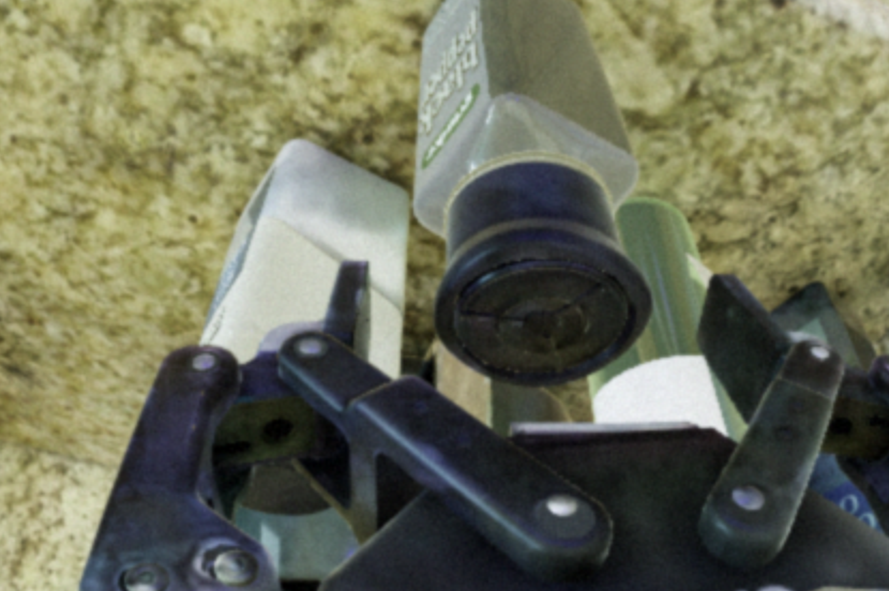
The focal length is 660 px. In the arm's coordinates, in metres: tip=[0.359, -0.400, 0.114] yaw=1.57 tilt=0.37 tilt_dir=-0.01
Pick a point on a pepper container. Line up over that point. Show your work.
Pepper container: at (491, 153)
Spot straight below the gripper: (532, 226)
Offset right in the image ≈ -0.014 m
Offset up in the image ≈ 0.021 m
Image right, in the arm's axes = (cos(yaw), sin(yaw)) = (cos(1.57), sin(1.57)) = (0.001, 1.000)
Image up, in the arm's axes = (-sin(yaw), cos(yaw)) = (-1.000, 0.001)
Move = offset right * image right + offset up * image up = -0.014 * (0.001, 1.000) + 0.021 * (-1.000, 0.001) = (-0.021, -0.014) m
Goal = tip + move = (0.359, -0.400) + (-0.021, -0.014) = (0.338, -0.414) m
Length of the move = sqrt((-0.021)^2 + (-0.014)^2) = 0.025 m
Lined up already (within 0.02 m)? 0.025 >= 0.02, so no
